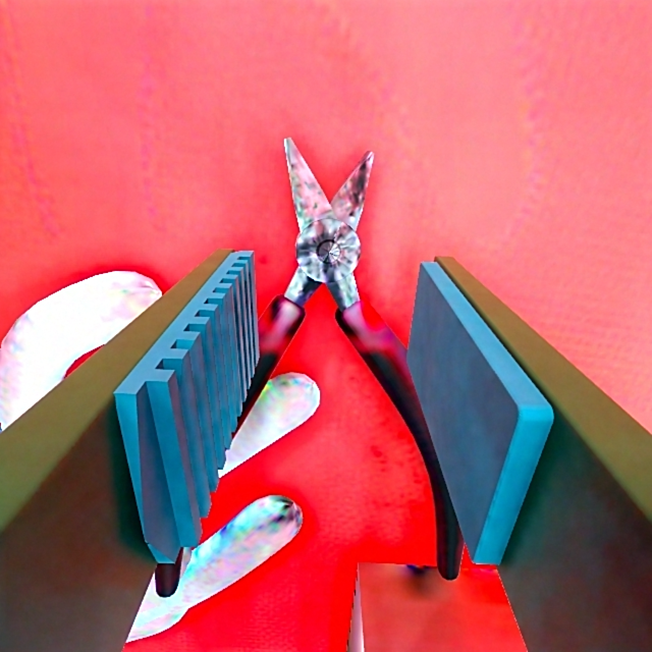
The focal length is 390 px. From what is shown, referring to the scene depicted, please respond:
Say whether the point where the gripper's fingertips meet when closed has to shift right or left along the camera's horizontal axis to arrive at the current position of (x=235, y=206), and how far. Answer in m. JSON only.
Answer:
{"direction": "left", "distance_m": 0.024}

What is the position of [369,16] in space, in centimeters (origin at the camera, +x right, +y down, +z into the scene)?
(0.9, -6.6, 8.3)

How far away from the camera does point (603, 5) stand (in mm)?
82

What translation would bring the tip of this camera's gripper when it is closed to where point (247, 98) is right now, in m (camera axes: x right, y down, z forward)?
(-0.020, -0.049, 0.009)

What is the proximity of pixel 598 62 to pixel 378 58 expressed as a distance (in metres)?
0.05

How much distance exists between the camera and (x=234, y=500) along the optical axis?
13.8cm

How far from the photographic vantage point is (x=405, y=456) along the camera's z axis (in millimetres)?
130

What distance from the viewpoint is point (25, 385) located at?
0.11m

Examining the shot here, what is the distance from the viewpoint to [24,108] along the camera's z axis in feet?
0.30

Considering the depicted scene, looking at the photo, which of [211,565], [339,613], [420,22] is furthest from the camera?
[339,613]

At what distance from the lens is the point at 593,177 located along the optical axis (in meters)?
0.10

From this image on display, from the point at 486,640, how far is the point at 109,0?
203 mm

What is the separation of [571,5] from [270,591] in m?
0.20

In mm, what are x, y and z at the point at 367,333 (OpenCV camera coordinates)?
(11, 2, 102)

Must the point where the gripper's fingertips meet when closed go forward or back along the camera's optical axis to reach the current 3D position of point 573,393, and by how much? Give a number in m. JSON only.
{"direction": "back", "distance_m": 0.044}

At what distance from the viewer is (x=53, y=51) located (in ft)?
0.28

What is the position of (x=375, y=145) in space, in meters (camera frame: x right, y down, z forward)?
(0.012, -0.043, 0.093)

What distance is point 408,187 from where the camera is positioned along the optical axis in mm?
97

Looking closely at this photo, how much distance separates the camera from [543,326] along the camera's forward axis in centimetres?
11.1

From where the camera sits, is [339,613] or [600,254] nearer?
[600,254]

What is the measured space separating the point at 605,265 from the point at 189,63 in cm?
11.5

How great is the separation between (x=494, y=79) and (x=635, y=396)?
101mm

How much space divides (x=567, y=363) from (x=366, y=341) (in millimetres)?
63

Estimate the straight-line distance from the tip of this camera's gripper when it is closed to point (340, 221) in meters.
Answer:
0.03

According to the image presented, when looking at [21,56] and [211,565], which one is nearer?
[21,56]

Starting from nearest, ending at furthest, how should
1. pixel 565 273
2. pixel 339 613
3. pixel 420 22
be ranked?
1. pixel 420 22
2. pixel 565 273
3. pixel 339 613

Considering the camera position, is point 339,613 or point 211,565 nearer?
point 211,565
